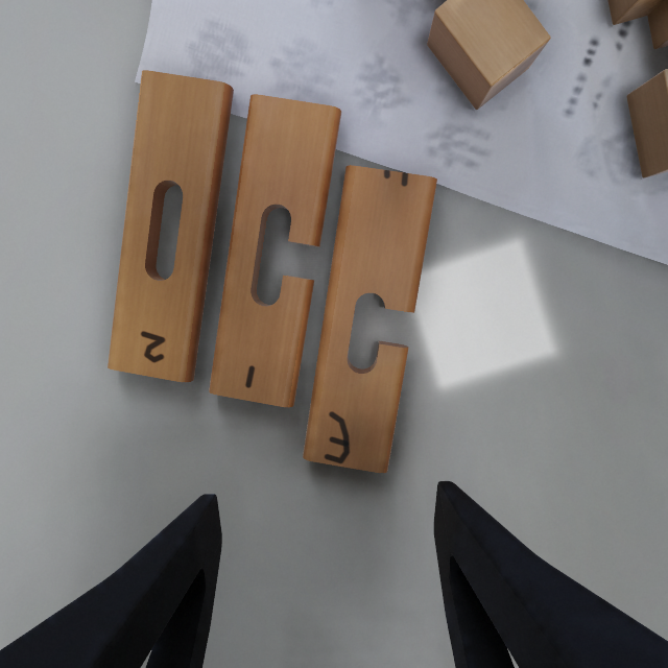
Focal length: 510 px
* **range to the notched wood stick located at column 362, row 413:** 16.0 cm
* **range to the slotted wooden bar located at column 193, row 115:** 15.3 cm
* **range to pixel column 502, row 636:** 7.1 cm
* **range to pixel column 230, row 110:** 15.7 cm
